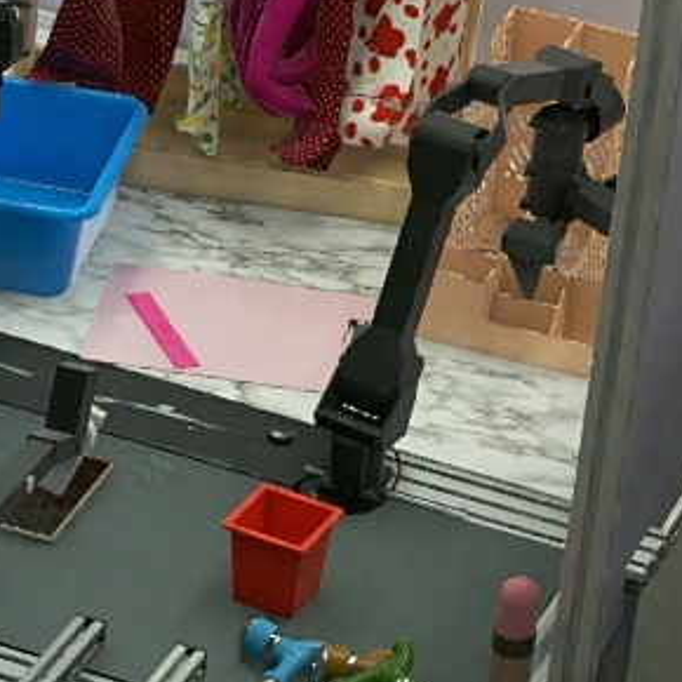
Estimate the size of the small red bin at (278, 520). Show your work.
Physical size ≈ 12.2 cm
Edges: (253, 608), (292, 491)
Apparent size = √((292 − 253)² + (608 − 491)²) = 123 px
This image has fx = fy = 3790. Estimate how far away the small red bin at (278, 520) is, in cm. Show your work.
Distance from the camera = focal length × physical size ÷ apparent size = 3790 × 12.2 ÷ 123 = 375.9 cm
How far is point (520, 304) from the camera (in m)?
4.23
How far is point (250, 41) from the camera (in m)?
4.26
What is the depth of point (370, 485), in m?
3.93
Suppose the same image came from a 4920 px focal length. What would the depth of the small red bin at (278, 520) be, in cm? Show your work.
Distance from the camera = focal length × physical size ÷ apparent size = 4920 × 12.2 ÷ 123 = 488.0 cm
